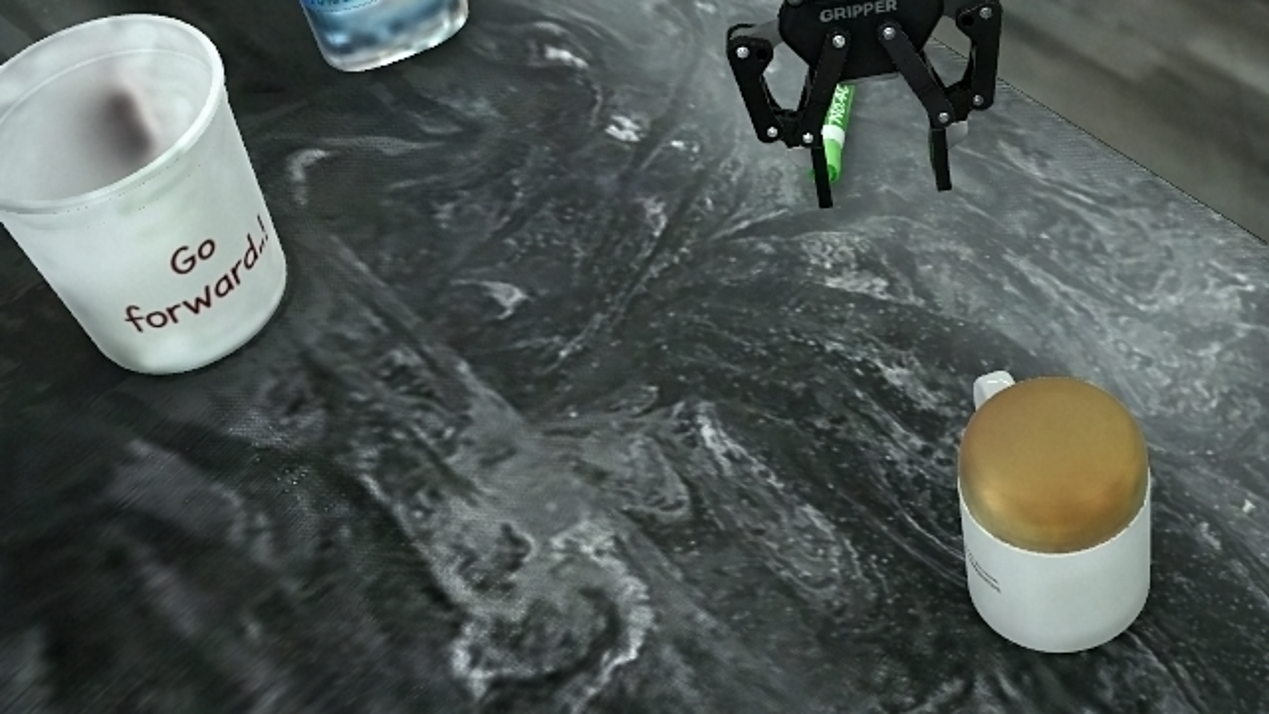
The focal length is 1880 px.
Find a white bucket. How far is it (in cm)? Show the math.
Location: (175, 260)
Endpoints: (74, 26), (184, 370)
Apparent size = sqrt((184 - 74)^2 + (370 - 26)^2) = 361 px
Real size: about 21.3 cm
Depth = focal length * real size / apparent size = 1880 * 21.3 / 361 = 110.9 cm
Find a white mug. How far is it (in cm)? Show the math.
Location: (1065, 568)
Endpoints: (1053, 377), (1053, 652)
Apparent size = 652 - 377 = 275 px
Real size: about 13.5 cm
Depth = focal length * real size / apparent size = 1880 * 13.5 / 275 = 92.3 cm
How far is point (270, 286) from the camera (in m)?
1.139
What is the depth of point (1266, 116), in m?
2.444
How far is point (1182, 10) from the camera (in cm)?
260.3
